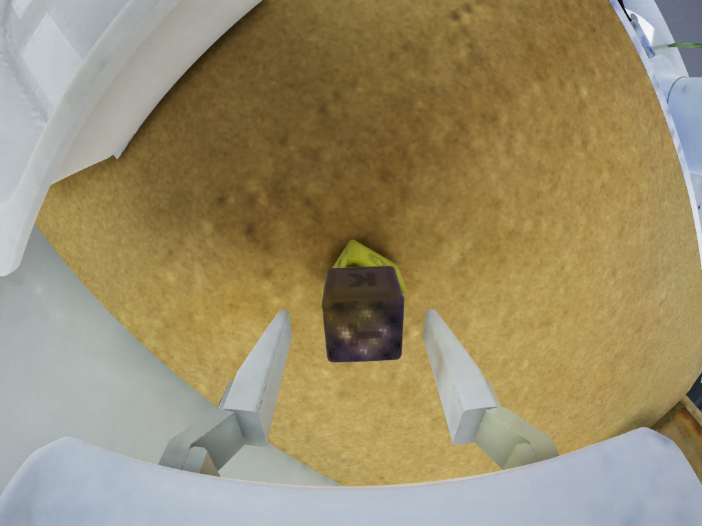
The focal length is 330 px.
How far away does the surface at column 265, row 88 sit from the point where this was shot? [centimetres]
17.1
How far would I have to move to get from the dark purple die at column 358, row 322 to the surface at column 35, row 189 in a straight line? [centimetres]
15.6
How far is the dark purple die at column 358, row 322 from where the picture was taken? [centimetres]
14.6
